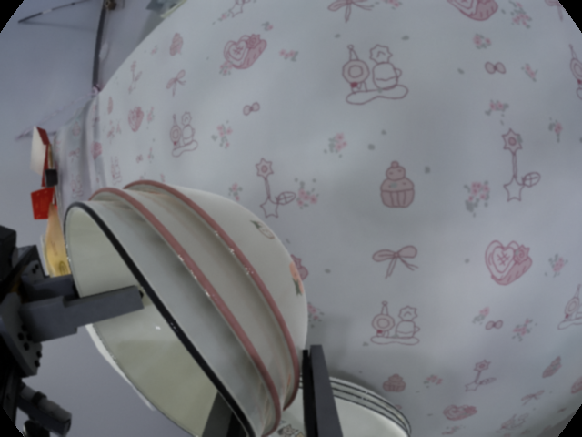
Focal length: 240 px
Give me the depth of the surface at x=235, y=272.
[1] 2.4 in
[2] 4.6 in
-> 1
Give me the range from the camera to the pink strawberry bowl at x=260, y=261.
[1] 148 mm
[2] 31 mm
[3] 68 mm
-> 3
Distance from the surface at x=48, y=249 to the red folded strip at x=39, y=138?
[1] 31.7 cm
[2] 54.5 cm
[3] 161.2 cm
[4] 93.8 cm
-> 1
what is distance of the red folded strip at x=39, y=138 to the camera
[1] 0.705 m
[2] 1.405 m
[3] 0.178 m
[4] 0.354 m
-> 4
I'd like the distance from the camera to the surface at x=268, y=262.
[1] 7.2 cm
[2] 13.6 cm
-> 1
